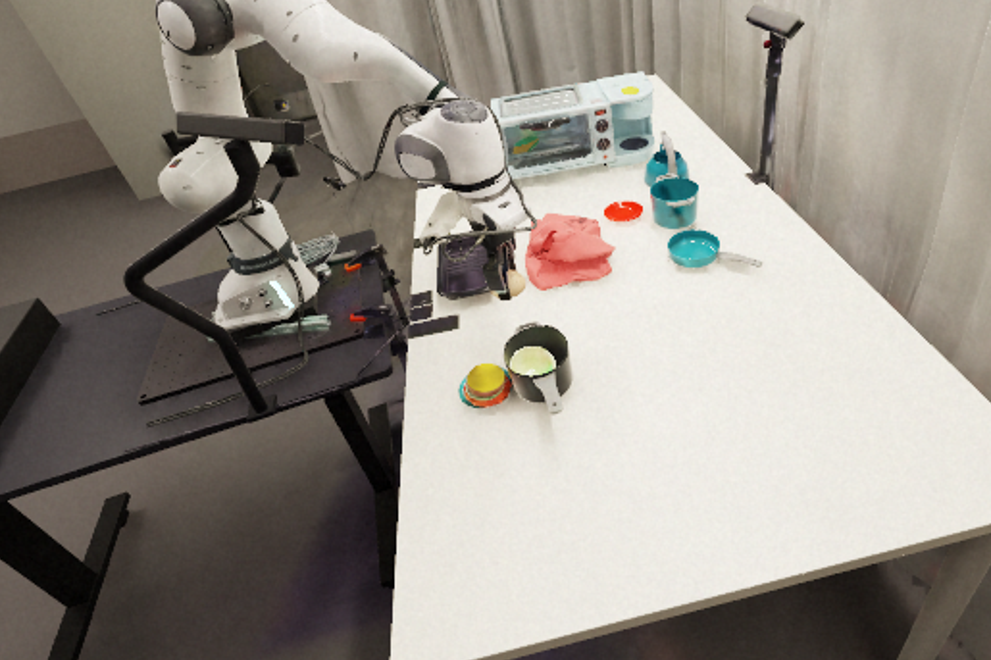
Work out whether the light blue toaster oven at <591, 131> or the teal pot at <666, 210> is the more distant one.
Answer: the light blue toaster oven
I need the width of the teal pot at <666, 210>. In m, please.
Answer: about 0.11 metres
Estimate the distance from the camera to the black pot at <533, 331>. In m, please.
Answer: about 1.05 metres
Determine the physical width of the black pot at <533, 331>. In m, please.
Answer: about 0.10 metres
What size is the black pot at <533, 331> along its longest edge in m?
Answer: about 0.15 metres
